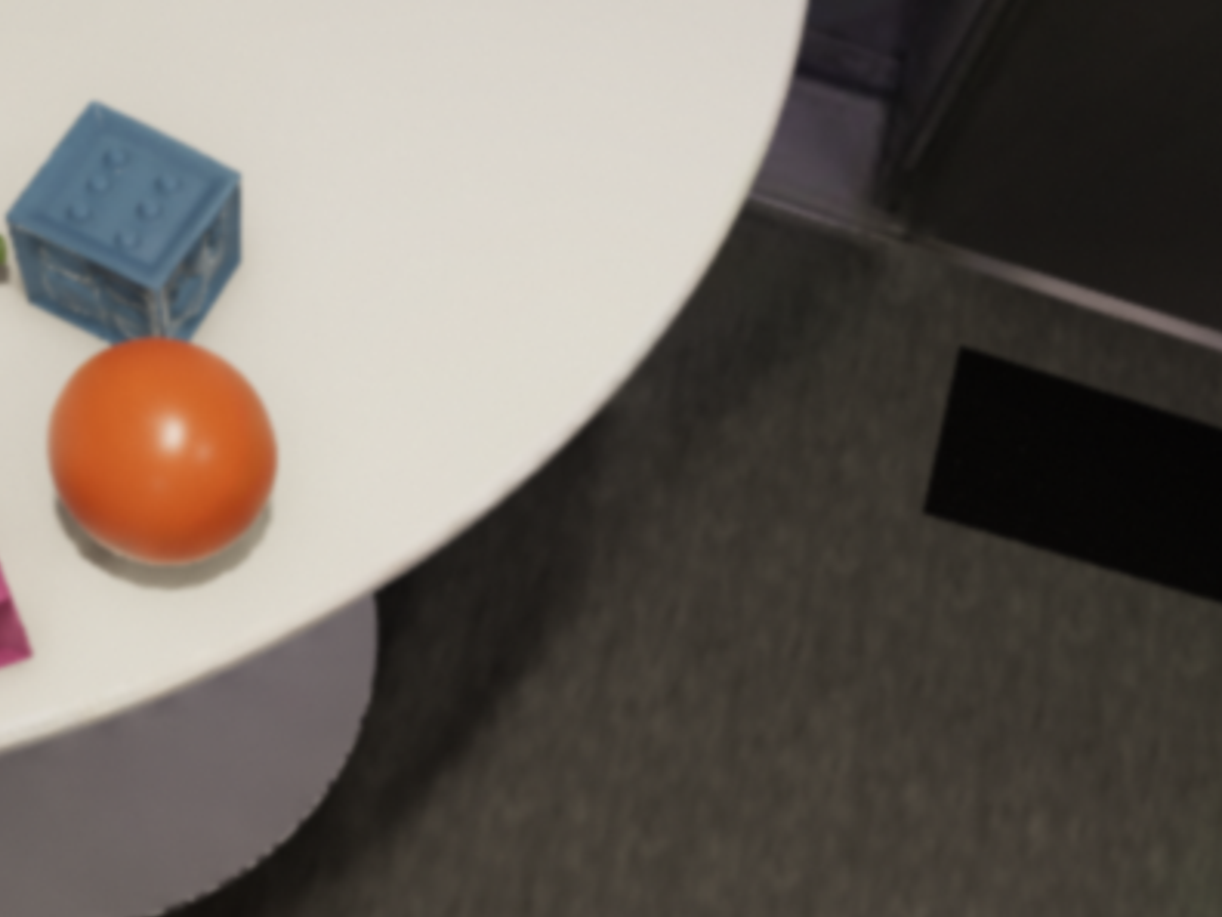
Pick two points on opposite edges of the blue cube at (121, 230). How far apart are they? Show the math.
Actual size ≈ 7.7 cm
Endpoints: (28, 184), (227, 283)
Apparent size = √((227 − 28)² + (283 − 184)²) = 222 px
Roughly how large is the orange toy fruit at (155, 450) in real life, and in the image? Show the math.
Actual size ≈ 6.9 cm
Endpoints: (47, 450), (276, 450)
Apparent size = 276 − 47 = 229 px
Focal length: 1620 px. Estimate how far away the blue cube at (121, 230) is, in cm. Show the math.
Distance = focal length × actual size ÷ apparent size = 1620 × 7.7 ÷ 222 = 56.2 cm
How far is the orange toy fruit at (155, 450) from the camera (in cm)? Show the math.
Distance = focal length × actual size ÷ apparent size = 1620 × 6.9 ÷ 229 = 48.8 cm
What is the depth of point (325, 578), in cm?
56.4
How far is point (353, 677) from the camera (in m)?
1.645
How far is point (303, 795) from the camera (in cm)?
159.5
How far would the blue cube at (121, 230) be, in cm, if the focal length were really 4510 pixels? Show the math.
Distance = focal length × actual size ÷ apparent size = 4510 × 7.7 ÷ 222 = 156.4 cm
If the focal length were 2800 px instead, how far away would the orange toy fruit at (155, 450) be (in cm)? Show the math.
Distance = focal length × actual size ÷ apparent size = 2800 × 6.9 ÷ 229 = 84.4 cm
